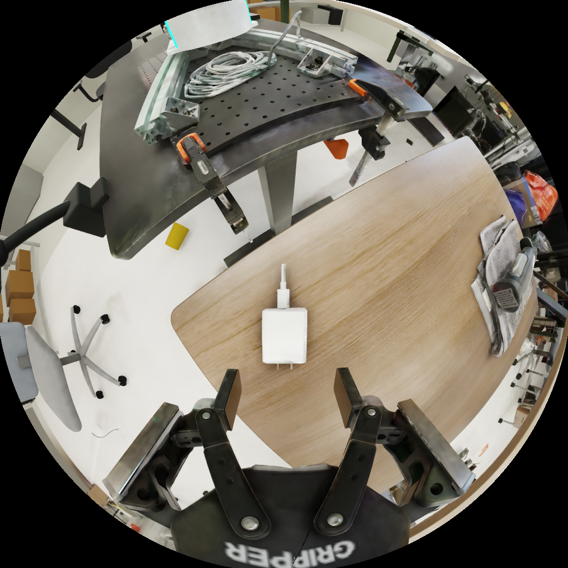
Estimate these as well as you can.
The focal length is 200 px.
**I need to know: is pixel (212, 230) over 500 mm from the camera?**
Yes

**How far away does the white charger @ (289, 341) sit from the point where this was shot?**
The z-distance from the camera to the white charger @ (289, 341) is 166 mm.

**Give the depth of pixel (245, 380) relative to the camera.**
The camera sees pixel (245, 380) at a depth of 187 mm.

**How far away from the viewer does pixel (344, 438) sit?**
Pixel (344, 438) lies at roughly 185 mm from the camera.

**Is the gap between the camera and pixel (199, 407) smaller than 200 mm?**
Yes

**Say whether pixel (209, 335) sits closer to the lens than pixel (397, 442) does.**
No

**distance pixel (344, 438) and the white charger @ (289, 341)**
distance from pixel (344, 438) to the white charger @ (289, 341) is roughly 158 mm

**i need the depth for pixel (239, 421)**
From the lens, pixel (239, 421) is about 874 mm away.

